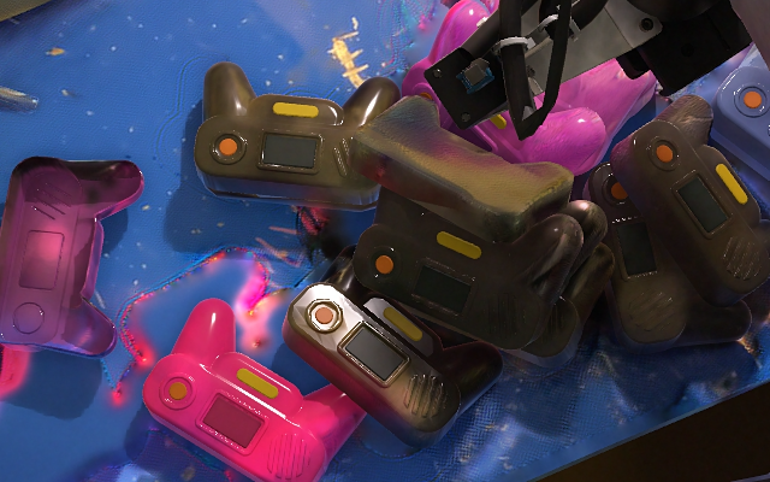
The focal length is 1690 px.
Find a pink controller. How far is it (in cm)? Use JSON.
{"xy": [244, 438], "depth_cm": 92.7}
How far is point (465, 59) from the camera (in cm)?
69.6
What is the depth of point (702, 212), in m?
0.931
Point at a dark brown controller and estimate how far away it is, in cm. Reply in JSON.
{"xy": [292, 200], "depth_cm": 97.7}
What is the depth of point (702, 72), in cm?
71.1
